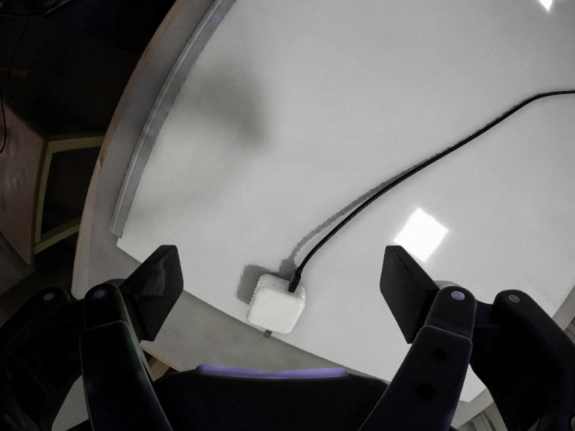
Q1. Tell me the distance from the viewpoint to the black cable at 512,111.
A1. Roughly 176 millimetres

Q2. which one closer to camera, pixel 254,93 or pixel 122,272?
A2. Pixel 254,93

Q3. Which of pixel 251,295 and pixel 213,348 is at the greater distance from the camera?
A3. Pixel 213,348

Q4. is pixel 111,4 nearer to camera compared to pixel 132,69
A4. Yes

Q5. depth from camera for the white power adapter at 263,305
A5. Roughly 220 millimetres

